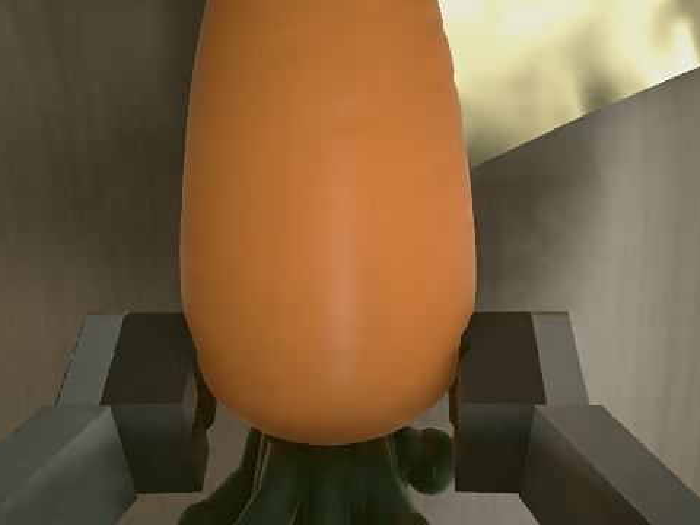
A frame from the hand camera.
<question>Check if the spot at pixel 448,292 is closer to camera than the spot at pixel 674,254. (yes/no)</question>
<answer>yes</answer>
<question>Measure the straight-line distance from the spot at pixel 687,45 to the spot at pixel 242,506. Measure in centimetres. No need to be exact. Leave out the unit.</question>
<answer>18</answer>
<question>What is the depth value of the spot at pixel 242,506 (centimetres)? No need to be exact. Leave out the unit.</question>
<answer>12</answer>
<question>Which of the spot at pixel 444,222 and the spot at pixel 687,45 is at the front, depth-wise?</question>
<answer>spot at pixel 444,222</answer>
